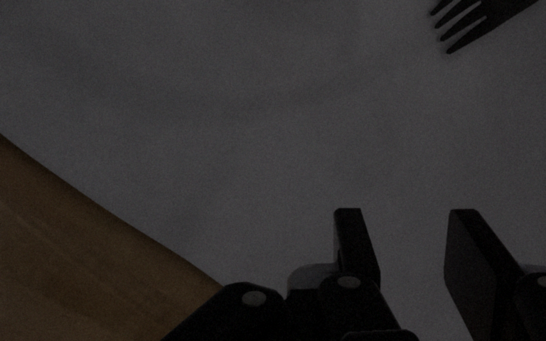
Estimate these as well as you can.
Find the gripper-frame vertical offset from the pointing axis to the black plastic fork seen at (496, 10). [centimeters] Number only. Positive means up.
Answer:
4.8
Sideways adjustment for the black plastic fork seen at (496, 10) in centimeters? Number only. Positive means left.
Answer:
-5.7
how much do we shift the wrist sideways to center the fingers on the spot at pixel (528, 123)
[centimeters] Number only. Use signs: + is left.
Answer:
-8.0
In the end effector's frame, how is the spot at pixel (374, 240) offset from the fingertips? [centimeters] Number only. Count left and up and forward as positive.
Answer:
-0.9, -4.9, 10.0
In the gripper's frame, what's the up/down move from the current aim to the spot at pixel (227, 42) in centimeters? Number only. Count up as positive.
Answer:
3.9
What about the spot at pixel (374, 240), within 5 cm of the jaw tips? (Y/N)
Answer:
N
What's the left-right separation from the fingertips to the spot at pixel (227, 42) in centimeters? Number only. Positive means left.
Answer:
5.2
